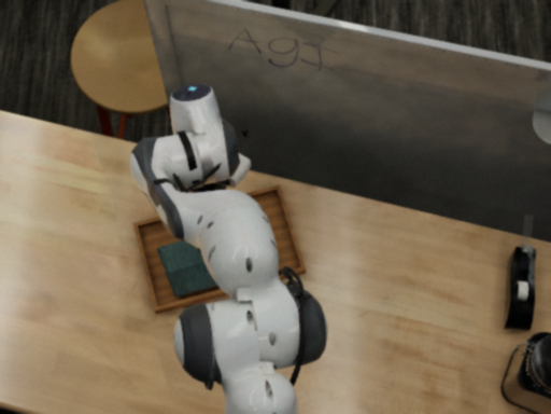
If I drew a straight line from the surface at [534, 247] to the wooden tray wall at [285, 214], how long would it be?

Roughly 1.7 ft.

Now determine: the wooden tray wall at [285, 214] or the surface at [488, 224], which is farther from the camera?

The surface at [488, 224].

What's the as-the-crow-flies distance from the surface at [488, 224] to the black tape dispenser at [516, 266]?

Roughly 1.5 ft.

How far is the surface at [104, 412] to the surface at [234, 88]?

Roughly 2.3 ft.

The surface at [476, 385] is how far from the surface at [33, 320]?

Roughly 2.9 ft.

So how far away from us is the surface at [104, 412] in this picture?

Roughly 6.0 ft.

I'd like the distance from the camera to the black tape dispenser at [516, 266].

Roughly 6.2 ft.

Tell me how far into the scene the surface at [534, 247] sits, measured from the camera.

Roughly 6.4 ft.

